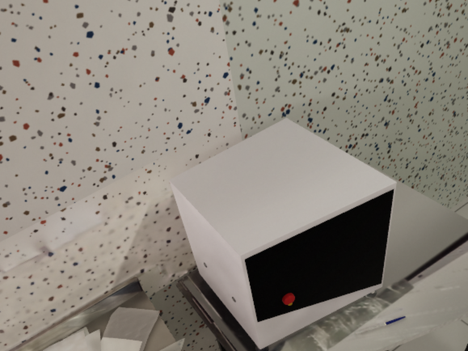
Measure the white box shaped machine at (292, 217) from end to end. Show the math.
Actual size ≈ 67.0 cm
Opposite edges: (249, 137), (340, 307)
Apparent size = √((340 − 249)² + (307 − 137)²) = 193 px
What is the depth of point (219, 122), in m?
1.561
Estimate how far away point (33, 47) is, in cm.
111.0
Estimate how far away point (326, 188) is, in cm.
127.2
